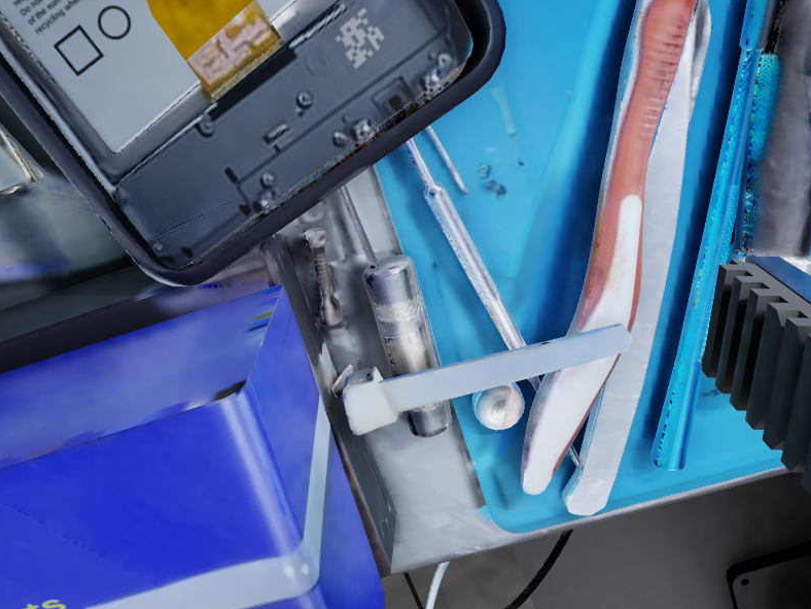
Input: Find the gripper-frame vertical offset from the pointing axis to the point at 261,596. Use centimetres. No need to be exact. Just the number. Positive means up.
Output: -6
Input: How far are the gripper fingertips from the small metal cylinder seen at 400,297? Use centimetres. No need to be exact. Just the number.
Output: 11
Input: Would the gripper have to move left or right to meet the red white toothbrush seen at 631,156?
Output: right
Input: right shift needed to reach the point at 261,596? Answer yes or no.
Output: No.
